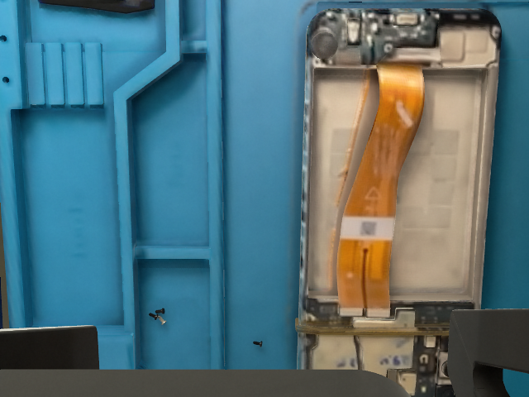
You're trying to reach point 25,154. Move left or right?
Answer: left
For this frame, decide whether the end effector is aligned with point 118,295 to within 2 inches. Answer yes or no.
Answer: no
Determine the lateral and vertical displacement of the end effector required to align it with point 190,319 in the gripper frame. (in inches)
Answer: left by 1.3, down by 1.6
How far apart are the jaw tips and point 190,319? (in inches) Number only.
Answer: 5.0
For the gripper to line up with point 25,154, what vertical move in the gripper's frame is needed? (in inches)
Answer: up by 1.2
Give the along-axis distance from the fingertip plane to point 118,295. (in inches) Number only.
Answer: 4.5
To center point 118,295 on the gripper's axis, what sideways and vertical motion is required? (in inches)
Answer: left by 2.5, down by 1.1
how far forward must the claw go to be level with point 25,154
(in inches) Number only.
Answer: 4.5
